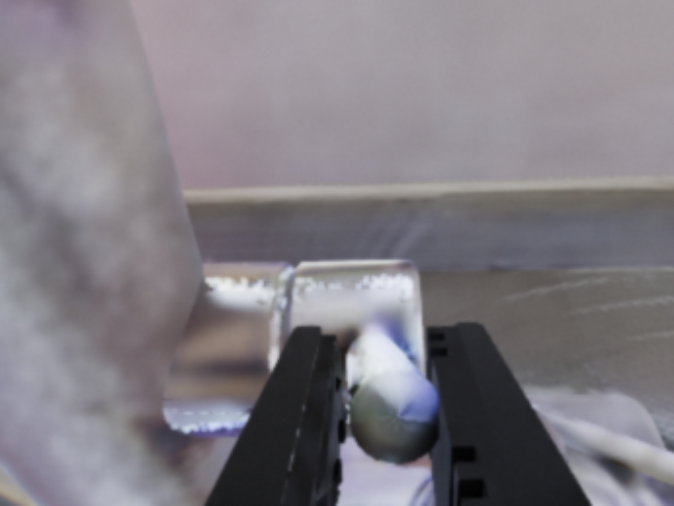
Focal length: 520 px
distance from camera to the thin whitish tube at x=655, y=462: 14.9 centimetres
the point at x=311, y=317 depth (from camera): 9.9 centimetres
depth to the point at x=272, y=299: 10.2 centimetres
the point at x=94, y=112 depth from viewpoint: 7.1 centimetres
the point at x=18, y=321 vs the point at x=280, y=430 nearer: the point at x=280, y=430
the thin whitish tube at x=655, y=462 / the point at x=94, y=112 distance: 17.1 centimetres
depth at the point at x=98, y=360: 8.7 centimetres
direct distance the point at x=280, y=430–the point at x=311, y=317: 5.3 centimetres
